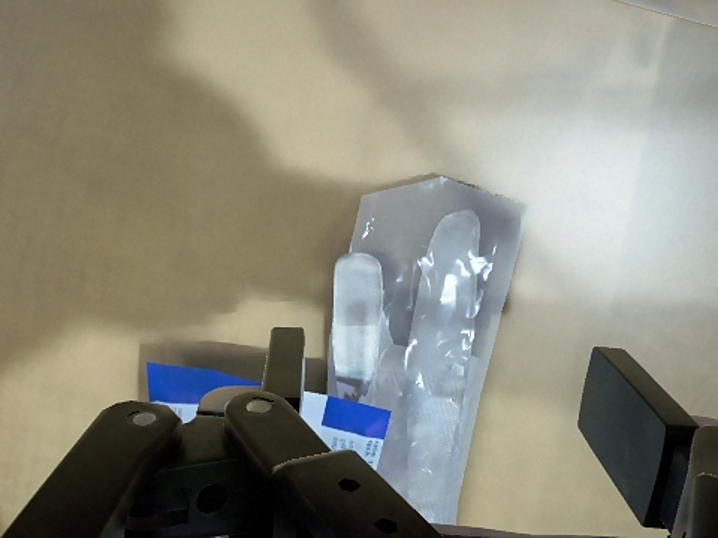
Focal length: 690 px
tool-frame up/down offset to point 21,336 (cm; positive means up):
-1.2
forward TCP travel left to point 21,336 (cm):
3.8
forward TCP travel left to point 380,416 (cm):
1.4
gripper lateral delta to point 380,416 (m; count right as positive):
-0.011
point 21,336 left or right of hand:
left
